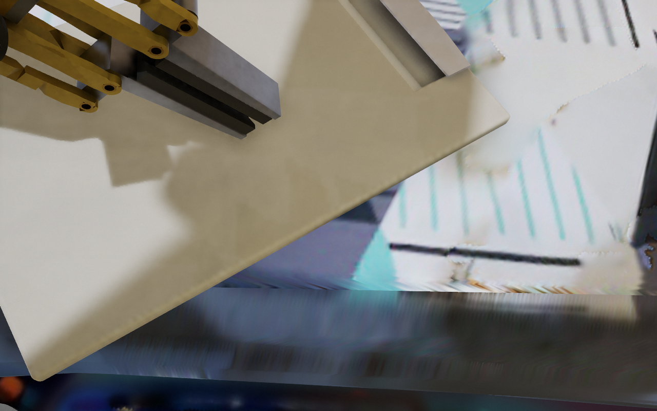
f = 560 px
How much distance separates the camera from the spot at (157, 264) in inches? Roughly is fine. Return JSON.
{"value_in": 11}
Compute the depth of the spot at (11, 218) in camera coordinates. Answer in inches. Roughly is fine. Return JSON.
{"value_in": 11}
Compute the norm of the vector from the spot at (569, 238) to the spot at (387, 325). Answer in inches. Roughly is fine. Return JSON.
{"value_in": 5}
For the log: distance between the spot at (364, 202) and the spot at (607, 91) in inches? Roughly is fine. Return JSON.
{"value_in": 8}
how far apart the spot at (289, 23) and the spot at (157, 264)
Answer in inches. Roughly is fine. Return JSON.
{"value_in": 7}
